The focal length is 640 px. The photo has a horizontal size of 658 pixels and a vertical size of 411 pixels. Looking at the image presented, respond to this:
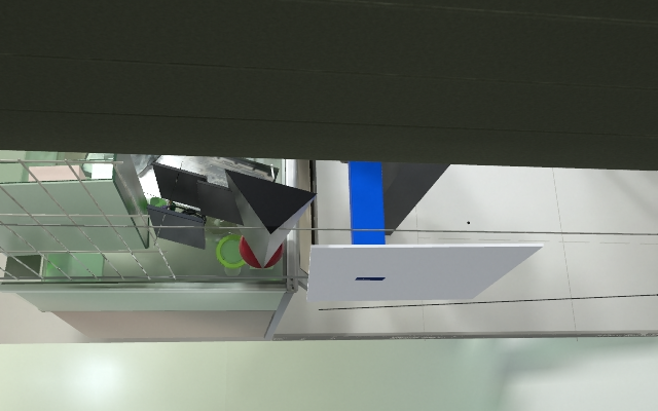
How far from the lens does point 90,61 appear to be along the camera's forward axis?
1.784 feet

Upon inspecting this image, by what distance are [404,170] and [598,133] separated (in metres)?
1.133

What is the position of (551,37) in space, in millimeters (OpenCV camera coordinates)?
(183, -138, 531)

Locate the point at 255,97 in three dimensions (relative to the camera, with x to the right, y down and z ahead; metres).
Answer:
(-0.070, -0.103, 0.610)

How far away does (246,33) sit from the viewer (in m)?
0.512

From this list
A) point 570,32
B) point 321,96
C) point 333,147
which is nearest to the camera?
point 570,32

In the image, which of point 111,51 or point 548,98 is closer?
point 111,51

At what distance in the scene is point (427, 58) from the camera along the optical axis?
1.820ft

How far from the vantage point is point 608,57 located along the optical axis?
56.2 cm

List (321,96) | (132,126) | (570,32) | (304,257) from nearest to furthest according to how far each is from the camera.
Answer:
(570,32), (321,96), (132,126), (304,257)

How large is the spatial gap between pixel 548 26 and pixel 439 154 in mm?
257

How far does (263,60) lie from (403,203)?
1.602 metres

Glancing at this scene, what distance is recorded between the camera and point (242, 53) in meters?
0.540

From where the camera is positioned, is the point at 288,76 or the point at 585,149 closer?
the point at 288,76

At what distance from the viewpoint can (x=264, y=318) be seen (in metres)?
1.857

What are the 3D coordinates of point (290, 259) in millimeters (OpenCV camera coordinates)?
(-90, 125, 1499)

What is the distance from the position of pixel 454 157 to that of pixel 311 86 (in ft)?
0.796

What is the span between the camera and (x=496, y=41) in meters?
0.534

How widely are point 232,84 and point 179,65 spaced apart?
5.4cm

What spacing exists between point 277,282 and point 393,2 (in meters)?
1.062

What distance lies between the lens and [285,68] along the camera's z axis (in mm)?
564

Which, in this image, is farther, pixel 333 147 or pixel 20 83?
pixel 333 147

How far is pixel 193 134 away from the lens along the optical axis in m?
0.682
